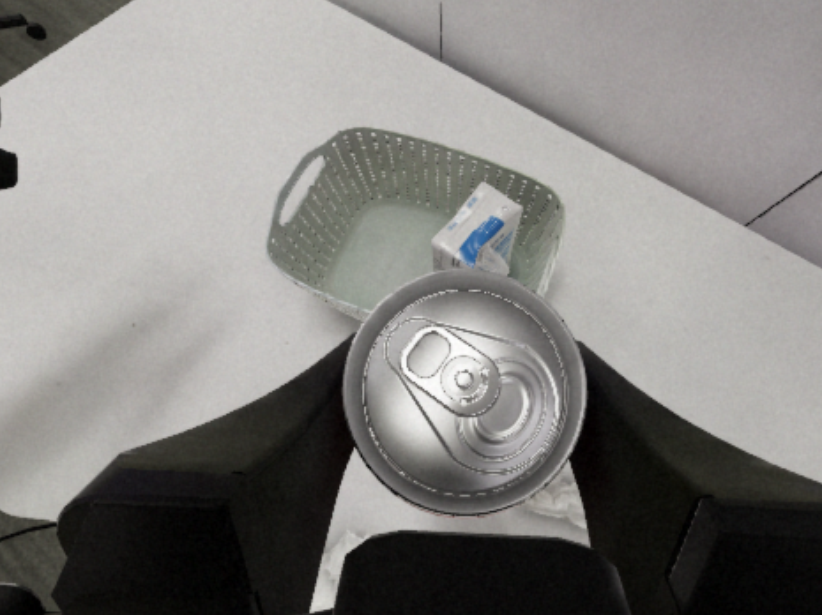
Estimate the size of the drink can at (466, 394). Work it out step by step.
Actual span ≈ 5.4 cm
Edges: (377, 305), (552, 480)
Span in the image = √((552 - 377)² + (480 - 305)²) = 247 px
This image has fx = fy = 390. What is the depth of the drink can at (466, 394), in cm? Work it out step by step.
Distance from the camera = focal length · actual span / span in the image = 390 · 5.4 / 247 = 8.5 cm
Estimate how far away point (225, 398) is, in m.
0.340
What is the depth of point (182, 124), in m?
0.449
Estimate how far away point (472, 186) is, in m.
0.352
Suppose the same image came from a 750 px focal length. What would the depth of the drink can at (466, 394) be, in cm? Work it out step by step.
Distance from the camera = focal length · actual span / span in the image = 750 · 5.4 / 247 = 16.4 cm
